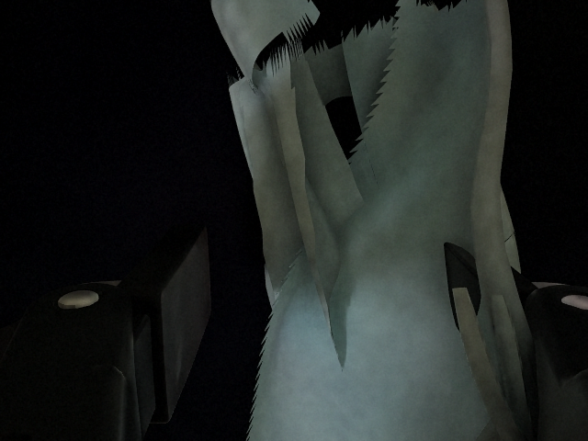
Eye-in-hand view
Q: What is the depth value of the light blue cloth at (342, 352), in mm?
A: ~92 millimeters.
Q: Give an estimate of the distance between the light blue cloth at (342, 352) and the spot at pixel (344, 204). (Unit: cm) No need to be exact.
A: ~3 centimeters.
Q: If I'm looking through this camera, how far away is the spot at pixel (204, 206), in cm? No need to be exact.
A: ~11 centimeters.
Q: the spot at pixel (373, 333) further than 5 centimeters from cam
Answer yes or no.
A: Yes.
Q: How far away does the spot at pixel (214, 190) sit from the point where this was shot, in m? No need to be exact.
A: ~0.11 meters.
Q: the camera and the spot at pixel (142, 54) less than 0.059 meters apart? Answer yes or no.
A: No.
